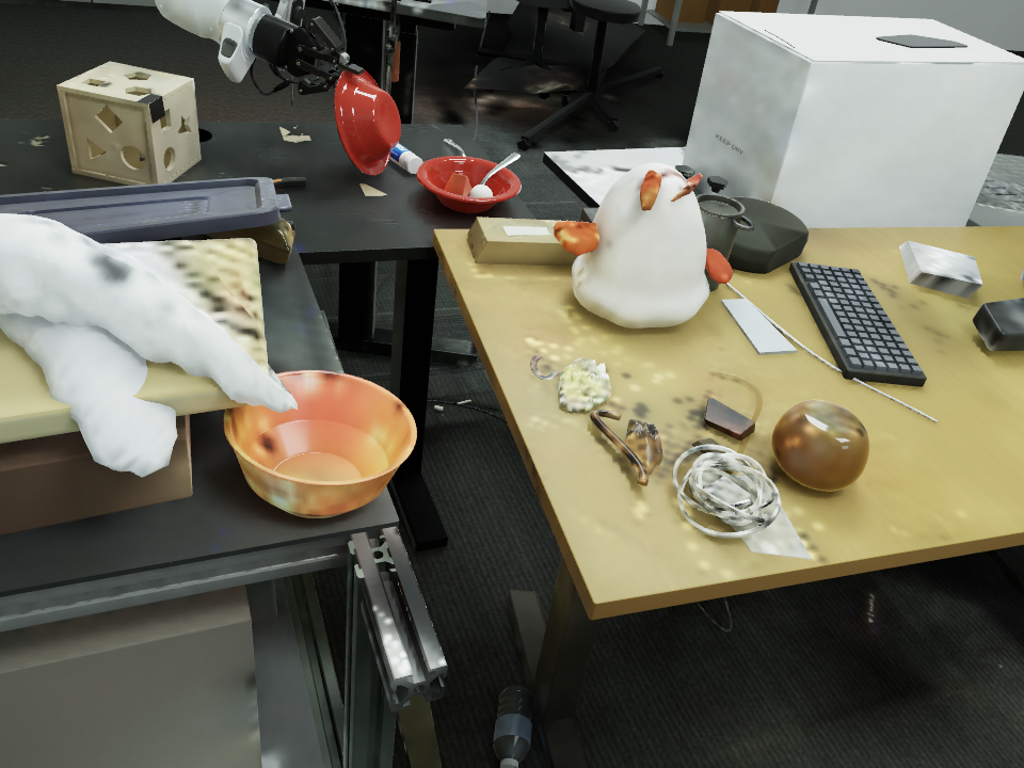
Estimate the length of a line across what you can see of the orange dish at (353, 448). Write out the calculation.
Actual size ≈ 16.6 cm
Opposite edges: (251, 487), (389, 391)
Apparent size = √((389 − 251)² + (487 − 391)²) = 168 px
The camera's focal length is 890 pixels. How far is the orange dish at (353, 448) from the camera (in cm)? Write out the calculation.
Distance from the camera = focal length × actual size ÷ apparent size = 890 × 16.6 ÷ 168 = 87.9 cm
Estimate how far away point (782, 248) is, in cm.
149.2
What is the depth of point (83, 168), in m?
1.397
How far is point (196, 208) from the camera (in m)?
1.062
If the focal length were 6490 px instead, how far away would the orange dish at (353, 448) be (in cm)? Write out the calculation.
Distance from the camera = focal length × actual size ÷ apparent size = 6490 × 16.6 ÷ 168 = 641.3 cm
